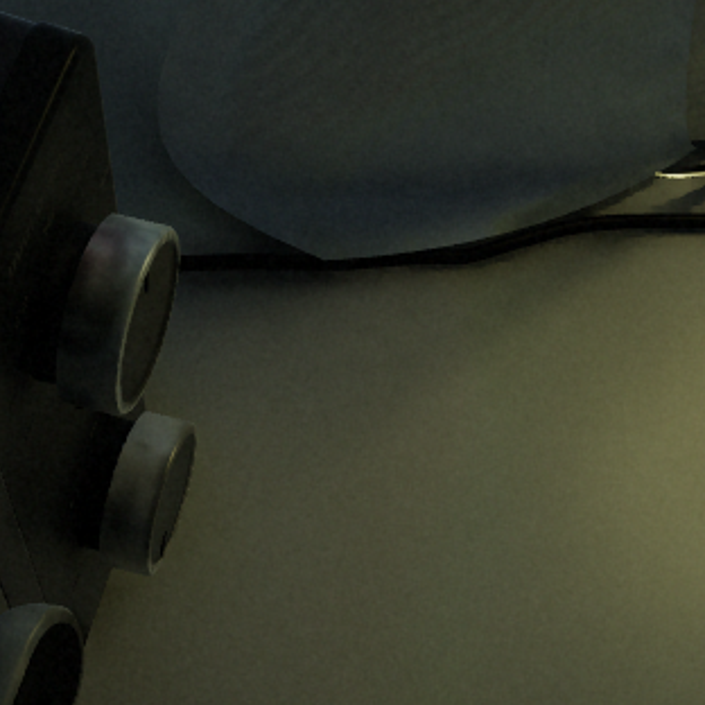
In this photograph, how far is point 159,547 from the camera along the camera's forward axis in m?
0.43

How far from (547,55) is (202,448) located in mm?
163

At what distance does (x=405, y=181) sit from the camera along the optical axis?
0.55 m

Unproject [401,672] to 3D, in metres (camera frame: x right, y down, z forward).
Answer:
(0.014, 0.093, 0.487)

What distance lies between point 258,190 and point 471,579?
0.14 meters

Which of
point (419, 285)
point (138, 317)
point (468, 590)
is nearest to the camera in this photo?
point (138, 317)

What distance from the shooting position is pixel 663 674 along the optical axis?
50.0 centimetres

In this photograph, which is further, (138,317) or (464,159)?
(464,159)

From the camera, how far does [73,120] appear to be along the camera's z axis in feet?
1.07

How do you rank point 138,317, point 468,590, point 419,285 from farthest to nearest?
point 419,285 → point 468,590 → point 138,317

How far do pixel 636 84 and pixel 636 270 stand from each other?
63mm

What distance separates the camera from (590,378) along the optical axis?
54.3 cm

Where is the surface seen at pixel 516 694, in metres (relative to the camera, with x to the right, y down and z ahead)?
(0.048, 0.100, 0.490)

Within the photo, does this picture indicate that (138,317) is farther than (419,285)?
No

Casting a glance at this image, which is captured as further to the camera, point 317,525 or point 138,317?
point 317,525

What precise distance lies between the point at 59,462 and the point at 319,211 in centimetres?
18.3

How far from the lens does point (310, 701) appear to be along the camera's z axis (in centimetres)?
47.9

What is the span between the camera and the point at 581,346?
0.55 m

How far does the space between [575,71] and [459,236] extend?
0.07 meters

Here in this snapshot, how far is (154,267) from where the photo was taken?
0.34m

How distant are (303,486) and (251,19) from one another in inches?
5.57

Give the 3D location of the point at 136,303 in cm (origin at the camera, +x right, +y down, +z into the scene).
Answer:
(-4.3, -1.0, 33.7)

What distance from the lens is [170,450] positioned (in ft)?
1.35
